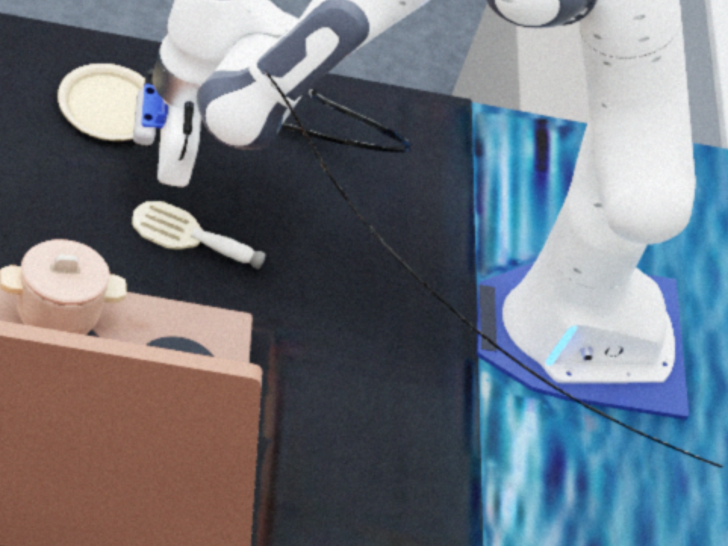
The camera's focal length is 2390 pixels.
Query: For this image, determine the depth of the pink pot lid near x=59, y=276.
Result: 8.8ft.
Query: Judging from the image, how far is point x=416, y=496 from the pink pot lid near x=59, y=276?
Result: 1.6ft.
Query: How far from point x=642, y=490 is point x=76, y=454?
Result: 2.4ft.
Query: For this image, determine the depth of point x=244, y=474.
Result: 8.1ft.
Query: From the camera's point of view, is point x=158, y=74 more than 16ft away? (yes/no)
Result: No.
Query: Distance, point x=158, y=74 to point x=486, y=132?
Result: 1.8ft.
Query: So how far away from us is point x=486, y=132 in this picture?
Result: 10.4ft.
